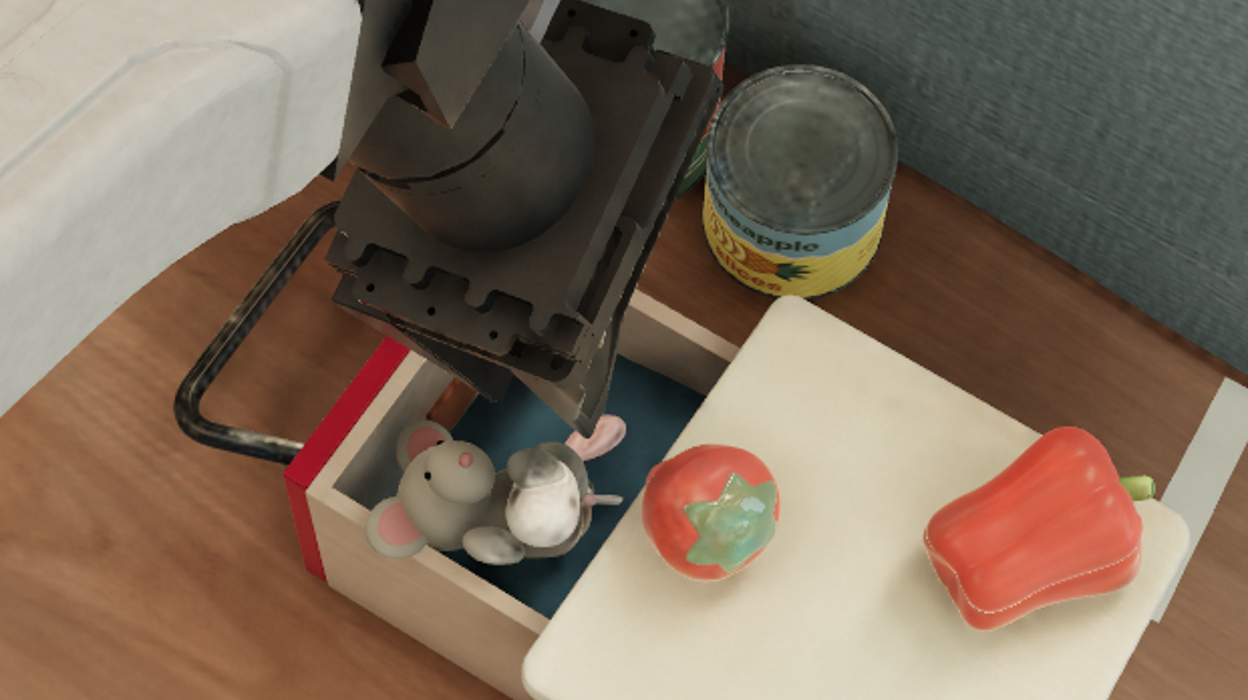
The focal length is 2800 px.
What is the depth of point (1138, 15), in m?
0.842
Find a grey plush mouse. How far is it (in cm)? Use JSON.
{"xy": [484, 501], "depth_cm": 84.2}
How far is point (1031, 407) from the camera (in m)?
0.961
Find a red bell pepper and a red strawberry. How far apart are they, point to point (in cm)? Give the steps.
Red bell pepper: at (1047, 491), depth ≈ 79.3 cm
Red strawberry: at (731, 499), depth ≈ 79.3 cm
Gap in the image plane ≈ 9.0 cm
Depth gap = 79.3 − 79.3 = 0.0 cm
Total distance = √(gap in the image plane² + depth gap²) = √(9.0² + 0.0²) = 9.0 cm
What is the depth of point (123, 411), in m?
0.948
